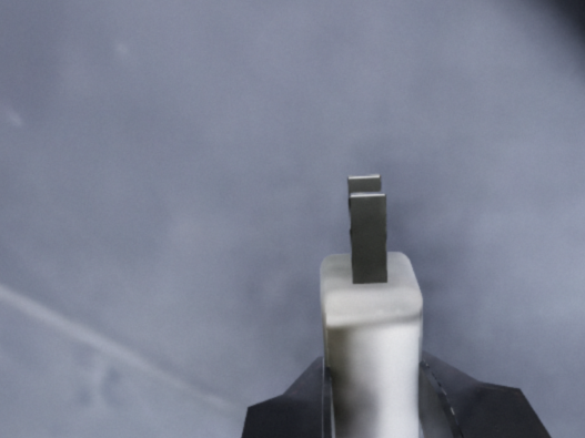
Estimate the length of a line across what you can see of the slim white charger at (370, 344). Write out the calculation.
Real span: about 1.8 cm
Endpoints: (323, 345), (421, 343)
Span in pixels = sqrt((421 - 323)^2 + (345 - 343)^2) = 98 px
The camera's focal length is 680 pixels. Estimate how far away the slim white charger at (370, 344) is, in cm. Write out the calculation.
Distance from the camera = focal length * real span / span in pixels = 680 * 1.8 / 98 = 12.5 cm
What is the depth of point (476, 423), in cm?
9.3
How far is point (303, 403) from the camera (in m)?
0.101
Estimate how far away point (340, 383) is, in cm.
12.4
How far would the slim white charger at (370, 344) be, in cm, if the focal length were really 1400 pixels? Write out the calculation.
Distance from the camera = focal length * real span / span in pixels = 1400 * 1.8 / 98 = 25.7 cm
